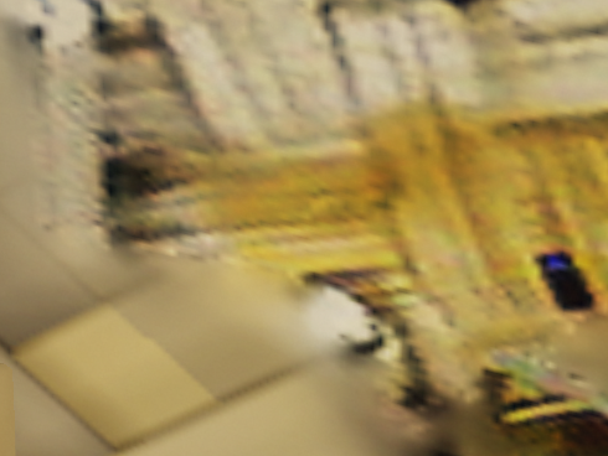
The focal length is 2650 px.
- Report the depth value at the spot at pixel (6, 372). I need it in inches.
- approximately 19.6 inches
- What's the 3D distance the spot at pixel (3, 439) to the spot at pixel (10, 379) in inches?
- approximately 0.7 inches
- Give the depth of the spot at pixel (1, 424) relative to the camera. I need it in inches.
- approximately 20.0 inches
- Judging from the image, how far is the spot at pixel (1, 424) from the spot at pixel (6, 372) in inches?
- approximately 0.6 inches
